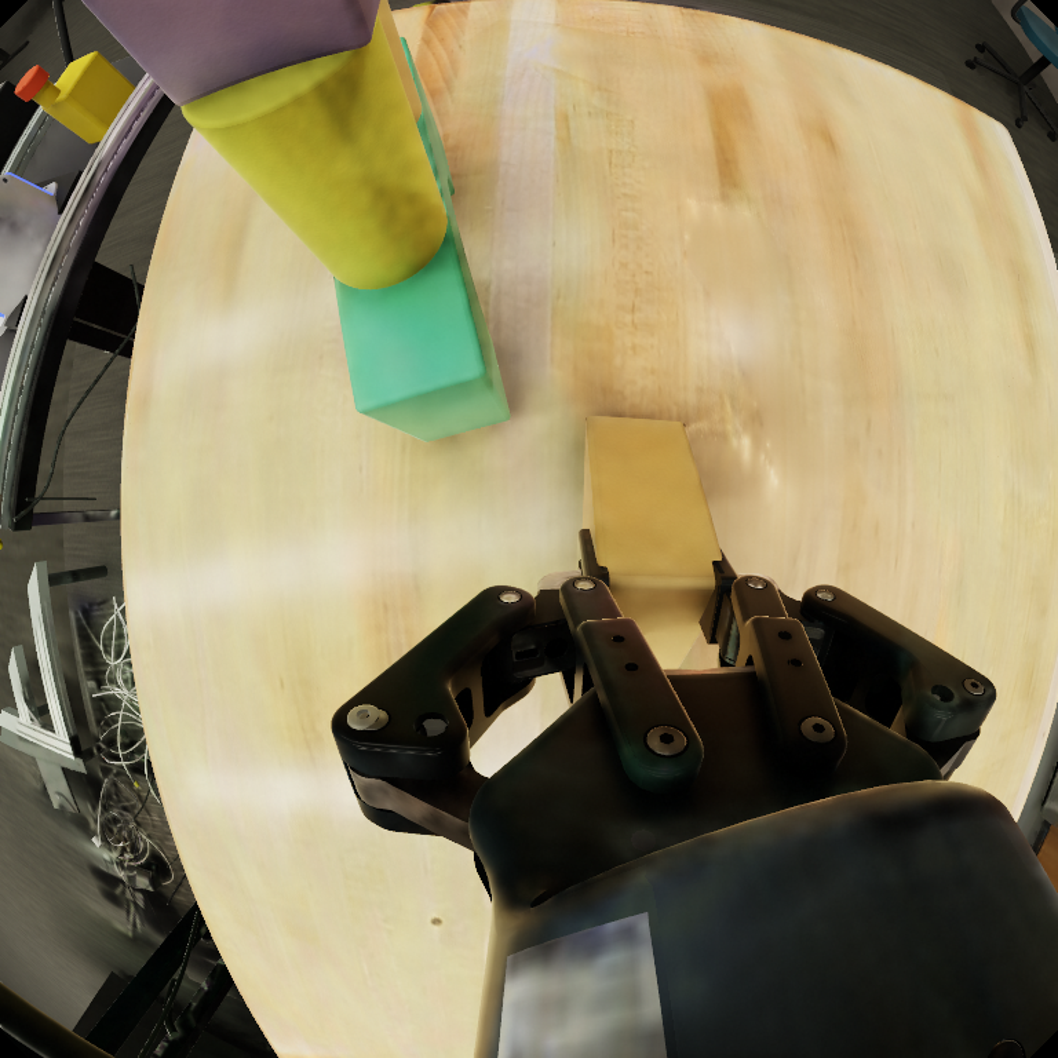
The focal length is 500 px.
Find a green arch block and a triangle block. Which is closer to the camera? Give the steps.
Green arch block: pixel (402, 334), depth ≈ 12.5 cm
Triangle block: pixel (633, 504), depth ≈ 15.0 cm
Comparison: 12.5 < 15.0
Answer: green arch block
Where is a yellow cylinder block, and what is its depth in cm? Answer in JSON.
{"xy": [317, 174], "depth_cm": 7.0}
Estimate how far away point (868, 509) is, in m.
0.194
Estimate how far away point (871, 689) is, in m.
0.096
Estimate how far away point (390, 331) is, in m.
0.125
